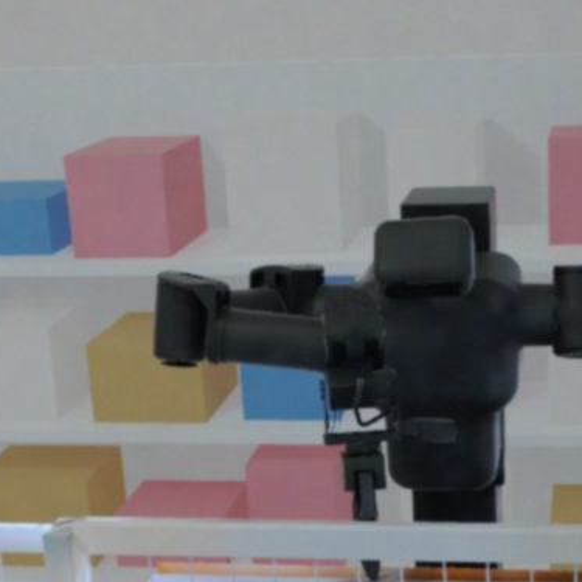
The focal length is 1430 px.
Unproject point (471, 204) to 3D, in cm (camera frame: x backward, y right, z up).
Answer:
(-235.5, 29.6, 14.3)

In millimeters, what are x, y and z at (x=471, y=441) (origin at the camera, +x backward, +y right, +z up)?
(-2257, 287, -239)

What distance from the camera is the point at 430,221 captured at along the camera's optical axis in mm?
2136

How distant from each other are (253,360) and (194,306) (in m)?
0.121

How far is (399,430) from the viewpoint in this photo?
186.2 cm

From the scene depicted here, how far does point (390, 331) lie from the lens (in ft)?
7.233

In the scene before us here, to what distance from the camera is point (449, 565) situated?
8.240ft

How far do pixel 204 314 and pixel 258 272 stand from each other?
25.7 cm

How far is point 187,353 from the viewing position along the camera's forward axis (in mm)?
2015

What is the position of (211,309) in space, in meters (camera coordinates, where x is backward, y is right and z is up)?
(-1.953, -0.107, -0.026)

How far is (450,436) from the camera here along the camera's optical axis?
1862mm

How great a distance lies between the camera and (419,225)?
6.996ft

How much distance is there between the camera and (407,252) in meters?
2.111

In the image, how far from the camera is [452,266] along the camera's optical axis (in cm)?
208.8
